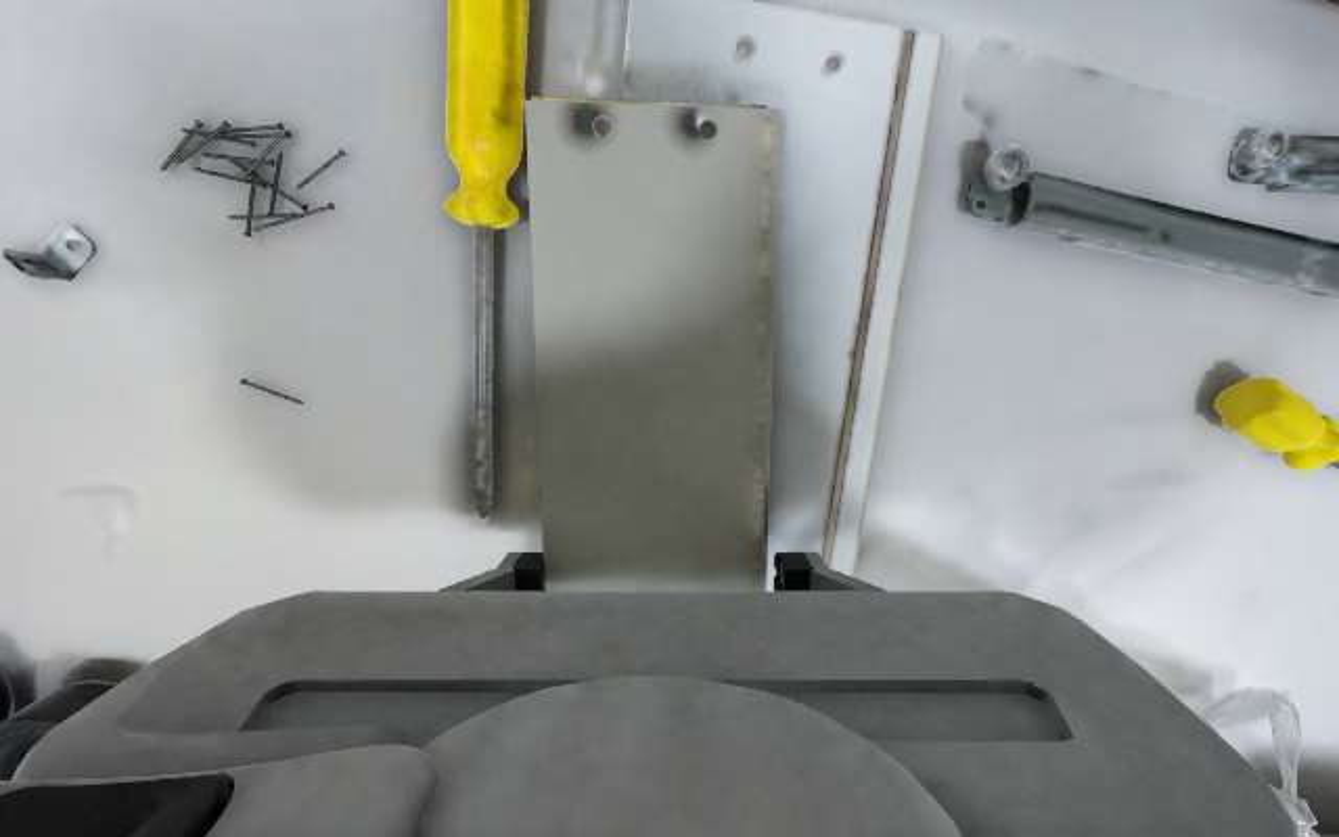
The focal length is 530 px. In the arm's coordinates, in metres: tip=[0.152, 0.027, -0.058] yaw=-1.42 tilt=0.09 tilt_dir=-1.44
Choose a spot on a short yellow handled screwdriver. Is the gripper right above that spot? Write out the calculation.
Short yellow handled screwdriver: pixel (1266, 427)
Where the gripper would land: (662, 564)
Error right in the image ≈ 0.250 m
Error up in the image ≈ 0.045 m
Image right, in the arm's axes = (cos(yaw), sin(yaw)) = (cos(-1.42), sin(-1.42)) = (0.150, -0.989)
Image up, in the arm's axes = (-sin(yaw), cos(yaw)) = (0.989, 0.150)
Move = error right × image right + error up × image up = 0.250 × (0.150, -0.989) + 0.045 × (0.989, 0.150) = (0.082, -0.240) m
Target = tip + move = (0.152, 0.027) + (0.082, -0.240) = (0.234, -0.213) m
Distance to move = √(0.082² + (-0.240)²) = 0.254 m
Lined up (within 0.02 m)? 0.254 ≥ 0.02, so no
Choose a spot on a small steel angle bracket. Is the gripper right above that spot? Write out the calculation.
Small steel angle bracket: pixel (59, 252)
Where the gripper would land: (662, 564)
Error right in the image ≈ -0.207 m
Error up in the image ≈ 0.111 m
Image right, in the arm's axes = (cos(yaw), sin(yaw)) = (cos(-1.42), sin(-1.42)) = (0.150, -0.989)
Image up, in the arm's axes = (-sin(yaw), cos(yaw)) = (0.989, 0.150)
Move = error right × image right + error up × image up = -0.207 × (0.150, -0.989) + 0.111 × (0.989, 0.150) = (0.079, 0.221) m
Target = tip + move = (0.152, 0.027) + (0.079, 0.221) = (0.231, 0.248) m
Distance to move = √(0.079² + 0.221²) = 0.235 m
Lined up (within 0.02 m)? 0.235 ≥ 0.02, so no
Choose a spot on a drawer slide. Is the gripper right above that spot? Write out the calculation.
Drawer slide: pixel (1283, 266)
Where the gripper would land: (662, 564)
Error right in the image ≈ 0.255 m
Error up in the image ≈ 0.110 m
Image right, in the arm's axes = (cos(yaw), sin(yaw)) = (cos(-1.42), sin(-1.42)) = (0.150, -0.989)
Image up, in the arm's axes = (-sin(yaw), cos(yaw)) = (0.989, 0.150)
Move = error right × image right + error up × image up = 0.255 × (0.150, -0.989) + 0.110 × (0.989, 0.150) = (0.147, -0.236) m
Target = tip + move = (0.152, 0.027) + (0.147, -0.236) = (0.299, -0.209) m
Distance to move = √(0.147² + (-0.236)²) = 0.278 m
Lined up (within 0.02 m)? 0.278 ≥ 0.02, so no
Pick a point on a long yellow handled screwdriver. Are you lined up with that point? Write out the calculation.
Long yellow handled screwdriver: pixel (496, 61)
Where the gripper would land: (662, 564)
Error right in the image ≈ -0.052 m
Error up in the image ≈ 0.169 m
Image right, in the arm's axes = (cos(yaw), sin(yaw)) = (cos(-1.42), sin(-1.42)) = (0.150, -0.989)
Image up, in the arm's axes = (-sin(yaw), cos(yaw)) = (0.989, 0.150)
Move = error right × image right + error up × image up = -0.052 × (0.150, -0.989) + 0.169 × (0.989, 0.150) = (0.159, 0.077) m
Target = tip + move = (0.152, 0.027) + (0.159, 0.077) = (0.311, 0.104) m
Distance to move = √(0.159² + 0.077²) = 0.177 m
Lined up (within 0.02 m)? 0.177 ≥ 0.02, so no
